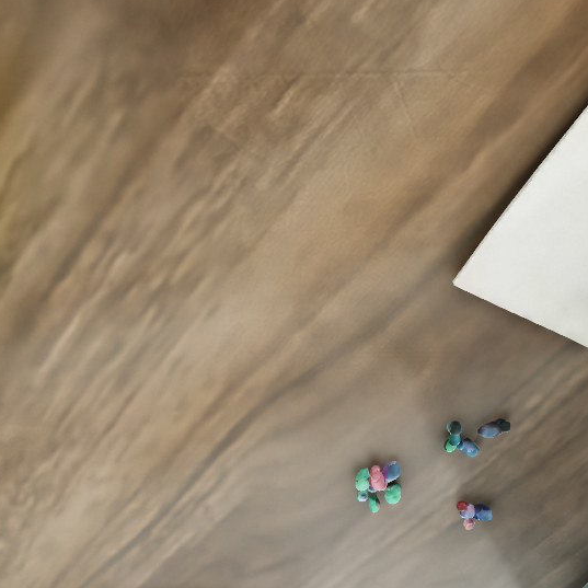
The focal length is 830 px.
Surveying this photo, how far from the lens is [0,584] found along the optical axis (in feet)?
0.97

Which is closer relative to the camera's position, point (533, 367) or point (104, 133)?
point (104, 133)

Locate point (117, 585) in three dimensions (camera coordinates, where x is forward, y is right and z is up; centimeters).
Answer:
(30.0, -6.4, -10.6)

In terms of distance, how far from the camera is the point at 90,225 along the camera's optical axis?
22.7 cm

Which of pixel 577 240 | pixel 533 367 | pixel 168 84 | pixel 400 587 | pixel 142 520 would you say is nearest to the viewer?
pixel 168 84

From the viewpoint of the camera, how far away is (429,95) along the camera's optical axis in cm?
21.4

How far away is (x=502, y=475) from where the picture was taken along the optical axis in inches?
11.21

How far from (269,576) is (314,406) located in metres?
0.08

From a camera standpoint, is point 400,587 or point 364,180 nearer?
point 364,180

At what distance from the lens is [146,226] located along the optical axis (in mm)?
228

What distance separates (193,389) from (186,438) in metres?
0.02

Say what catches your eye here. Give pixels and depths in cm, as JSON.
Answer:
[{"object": "spilt pebble", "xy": [394, 492], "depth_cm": 28.1}]

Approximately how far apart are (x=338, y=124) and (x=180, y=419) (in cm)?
10.8

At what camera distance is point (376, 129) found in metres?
0.22

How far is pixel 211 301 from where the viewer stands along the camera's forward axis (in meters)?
0.24

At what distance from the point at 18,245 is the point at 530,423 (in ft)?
0.56

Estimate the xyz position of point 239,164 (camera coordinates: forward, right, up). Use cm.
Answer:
(22.1, -1.5, 3.4)

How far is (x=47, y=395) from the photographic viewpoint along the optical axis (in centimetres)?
25.5
